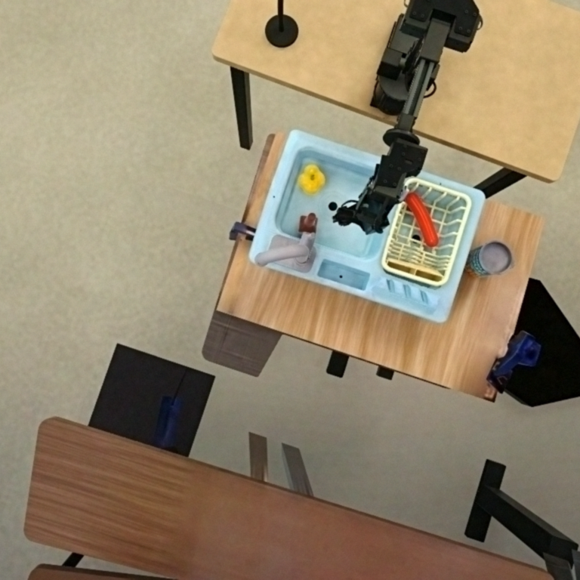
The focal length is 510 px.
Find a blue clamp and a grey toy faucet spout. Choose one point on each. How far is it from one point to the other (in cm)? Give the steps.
Blue clamp: at (526, 346), depth ≈ 96.5 cm
Grey toy faucet spout: at (294, 251), depth ≈ 79.8 cm
Offset in the image plane ≈ 47.7 cm
Depth offset = 96.5 − 79.8 = 16.7 cm
Total distance = √(offset in the image plane² + depth offset²) = √(47.7² + 16.7²) = 50.5 cm
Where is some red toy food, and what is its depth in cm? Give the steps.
Pixel: (431, 236)
Edges: (409, 192), (435, 246)
Span in the image = √((435 − 409)² + (246 − 192)²) = 60 px
True span ≈ 11.5 cm
Distance = focal length × true span / span in the image = 510 × 11.5 / 60 = 97.8 cm
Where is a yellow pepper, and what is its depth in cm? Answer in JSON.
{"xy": [313, 173], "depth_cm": 96.6}
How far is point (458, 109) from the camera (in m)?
1.099
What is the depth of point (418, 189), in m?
0.997
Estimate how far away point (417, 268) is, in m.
0.955
